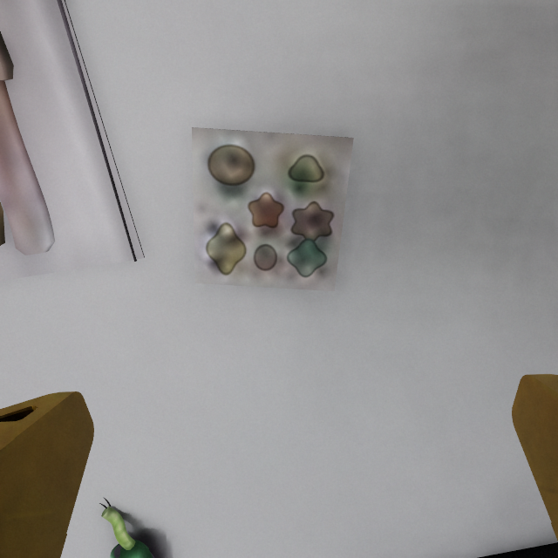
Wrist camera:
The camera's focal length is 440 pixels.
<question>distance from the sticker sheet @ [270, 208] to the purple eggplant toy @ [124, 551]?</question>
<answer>25.2 cm.</answer>
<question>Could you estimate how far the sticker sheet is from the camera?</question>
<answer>20.7 cm.</answer>
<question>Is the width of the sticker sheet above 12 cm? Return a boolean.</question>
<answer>False</answer>
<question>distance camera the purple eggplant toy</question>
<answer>29.2 cm.</answer>
